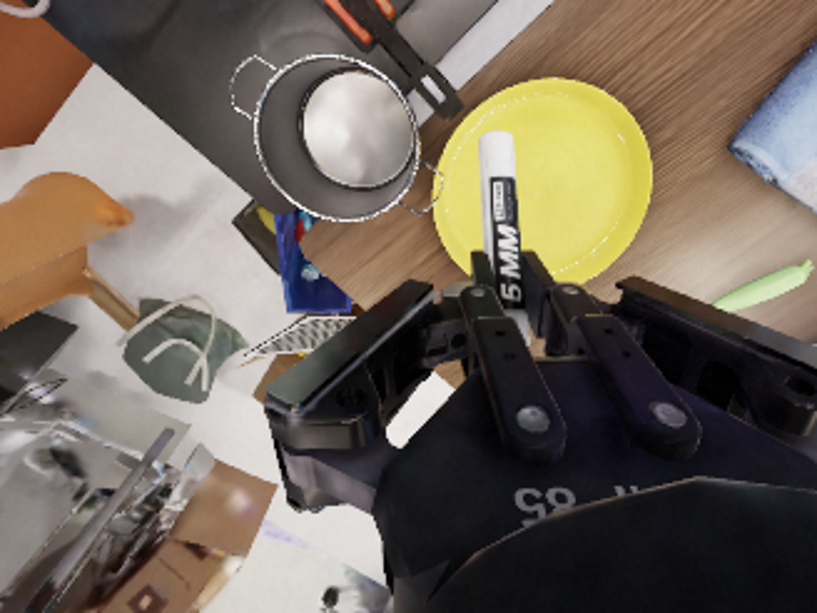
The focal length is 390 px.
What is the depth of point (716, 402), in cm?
10.7
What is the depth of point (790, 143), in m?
0.309
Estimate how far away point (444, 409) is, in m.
0.084
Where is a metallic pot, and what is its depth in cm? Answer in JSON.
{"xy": [357, 143], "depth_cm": 29.3}
